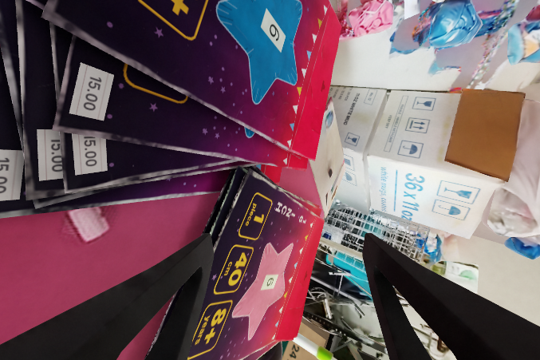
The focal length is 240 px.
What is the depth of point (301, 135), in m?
0.26
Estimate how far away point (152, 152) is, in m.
0.13
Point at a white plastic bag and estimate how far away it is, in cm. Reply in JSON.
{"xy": [521, 208], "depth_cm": 49.8}
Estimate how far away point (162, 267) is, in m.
0.08
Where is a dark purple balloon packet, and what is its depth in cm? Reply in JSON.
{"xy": [39, 130], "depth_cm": 9.3}
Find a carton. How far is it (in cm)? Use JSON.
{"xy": [440, 165], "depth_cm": 59.2}
